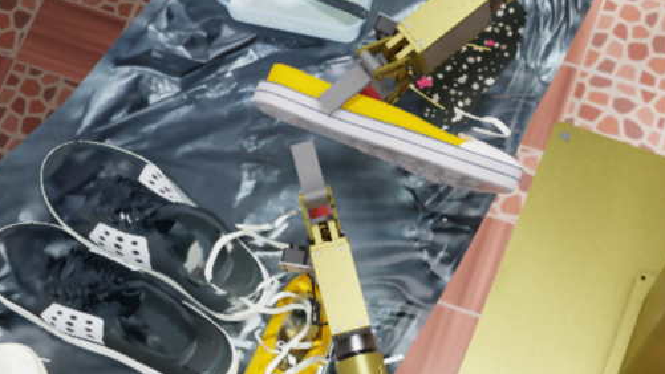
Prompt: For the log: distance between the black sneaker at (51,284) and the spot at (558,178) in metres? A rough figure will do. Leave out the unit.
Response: 0.7

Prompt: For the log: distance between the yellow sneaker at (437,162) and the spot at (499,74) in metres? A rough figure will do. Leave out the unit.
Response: 0.3

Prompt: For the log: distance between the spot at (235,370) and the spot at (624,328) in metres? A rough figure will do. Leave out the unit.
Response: 0.5

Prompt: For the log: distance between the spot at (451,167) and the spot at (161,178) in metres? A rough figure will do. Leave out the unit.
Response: 0.4

